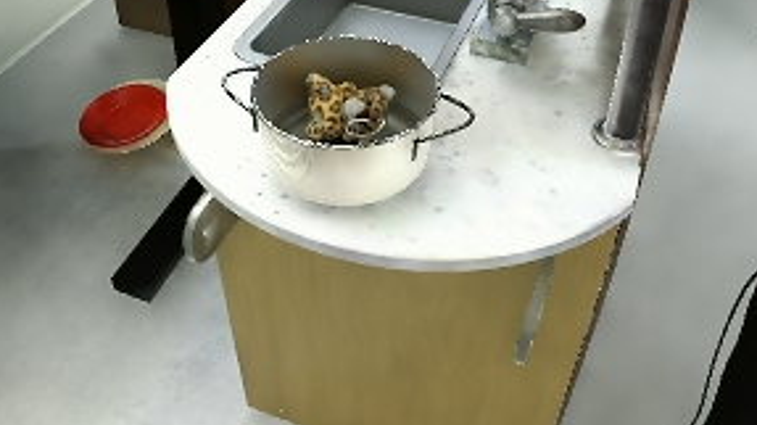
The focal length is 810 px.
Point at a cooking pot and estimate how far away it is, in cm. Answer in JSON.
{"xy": [357, 56], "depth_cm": 60.9}
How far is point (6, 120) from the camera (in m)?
1.538
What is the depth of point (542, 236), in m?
0.525
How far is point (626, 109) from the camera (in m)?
0.575
